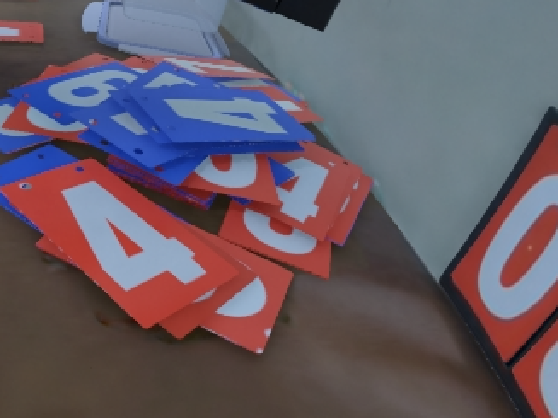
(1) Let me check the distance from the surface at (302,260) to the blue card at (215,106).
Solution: 0.146 metres
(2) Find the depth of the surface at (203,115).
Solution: 0.390 metres
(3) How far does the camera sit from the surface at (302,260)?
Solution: 0.351 metres
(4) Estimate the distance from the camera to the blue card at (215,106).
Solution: 0.411 metres
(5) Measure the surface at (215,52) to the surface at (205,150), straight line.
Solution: 0.330 metres
